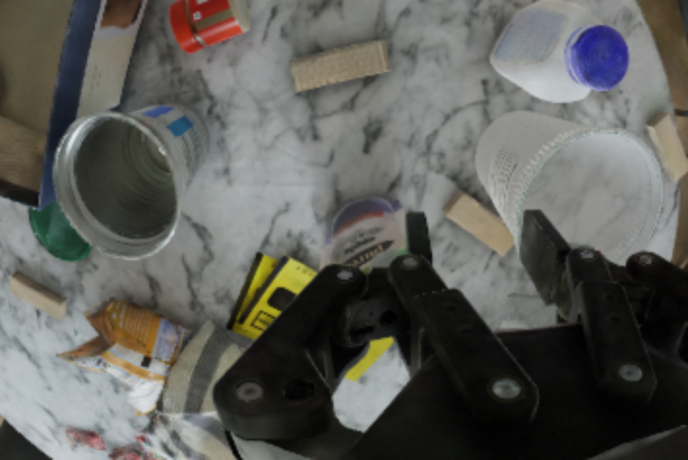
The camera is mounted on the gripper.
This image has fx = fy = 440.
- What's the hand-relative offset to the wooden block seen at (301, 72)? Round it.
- 10 cm left; 4 cm up; 19 cm forward
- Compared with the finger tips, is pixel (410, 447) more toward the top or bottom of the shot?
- bottom
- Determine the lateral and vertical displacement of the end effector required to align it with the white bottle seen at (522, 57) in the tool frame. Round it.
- 6 cm right; 6 cm up
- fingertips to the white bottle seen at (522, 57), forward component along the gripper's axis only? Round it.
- ~15 cm
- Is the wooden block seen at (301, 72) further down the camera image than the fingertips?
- no
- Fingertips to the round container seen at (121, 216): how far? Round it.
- ~25 cm
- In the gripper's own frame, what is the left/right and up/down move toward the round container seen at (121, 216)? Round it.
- 23 cm left; 4 cm down
